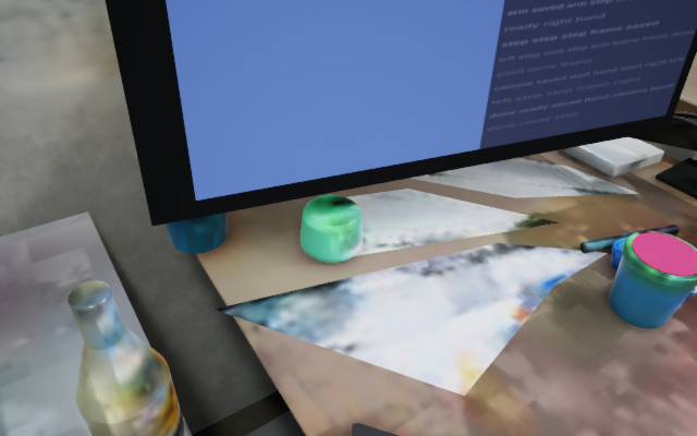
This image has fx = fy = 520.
**Question:** How much depth separates the bottle at column 133, row 375 from the green cup at column 334, row 216? Give it in inches. Number only.
**Answer:** 8.5

**Question:** Tell me the distance from the viewpoint to the blue tub at column 655, row 288. Give it in inches. Number only.
**Answer:** 19.4

**Question:** pixel column 159, row 241 vs pixel column 272, row 295, which is further away
**Answer:** pixel column 159, row 241

